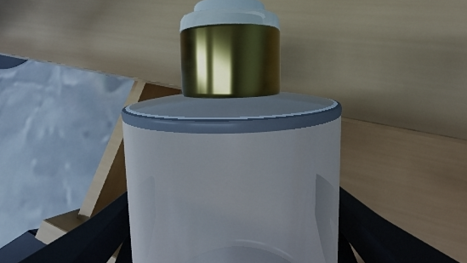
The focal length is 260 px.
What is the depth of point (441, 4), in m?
0.15
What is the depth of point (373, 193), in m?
0.23
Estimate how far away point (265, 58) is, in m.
0.07
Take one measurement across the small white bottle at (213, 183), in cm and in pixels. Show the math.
Actual span ≈ 5.6 cm
Endpoints: (126, 183), (339, 183)
Span in the image = 339 − 126 = 213 px
